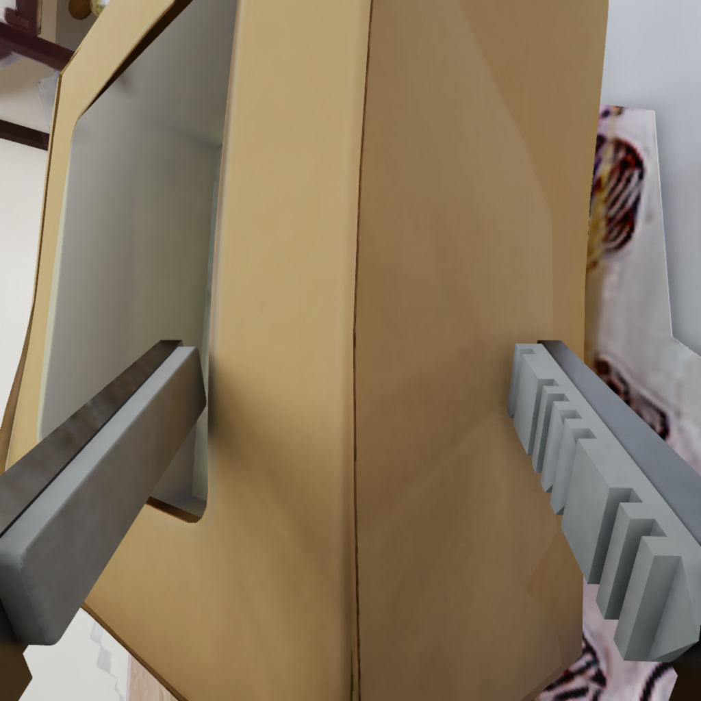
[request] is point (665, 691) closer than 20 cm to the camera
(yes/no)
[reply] yes
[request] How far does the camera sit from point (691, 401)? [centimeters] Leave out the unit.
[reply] 14.0
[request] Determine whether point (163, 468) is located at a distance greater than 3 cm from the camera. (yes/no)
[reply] yes
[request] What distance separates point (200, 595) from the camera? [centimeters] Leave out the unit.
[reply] 7.9
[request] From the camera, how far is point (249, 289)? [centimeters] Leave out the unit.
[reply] 7.3
